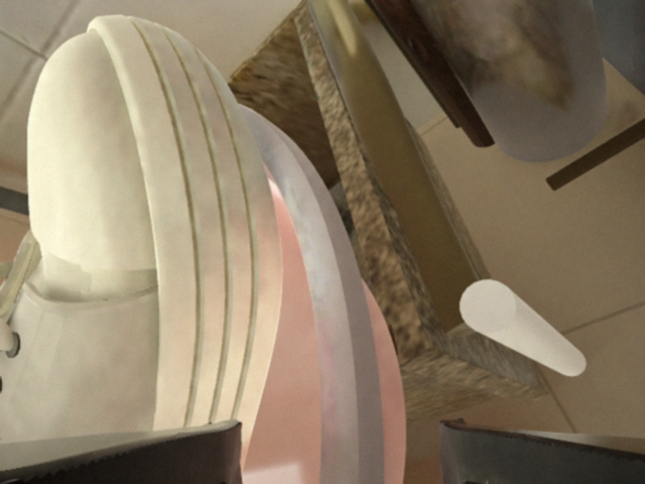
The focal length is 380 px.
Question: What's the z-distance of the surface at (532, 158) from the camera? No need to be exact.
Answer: Somewhere near 40 cm.

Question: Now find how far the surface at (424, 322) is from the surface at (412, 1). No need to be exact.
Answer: The distance is about 25 cm.

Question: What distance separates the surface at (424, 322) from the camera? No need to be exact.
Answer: Estimated at 18 cm.

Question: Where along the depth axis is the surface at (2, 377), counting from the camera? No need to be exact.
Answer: Roughly 10 cm from the viewpoint.

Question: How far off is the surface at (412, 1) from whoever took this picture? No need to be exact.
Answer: About 29 cm.

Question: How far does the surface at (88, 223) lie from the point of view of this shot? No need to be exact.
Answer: Depth: 9 cm.

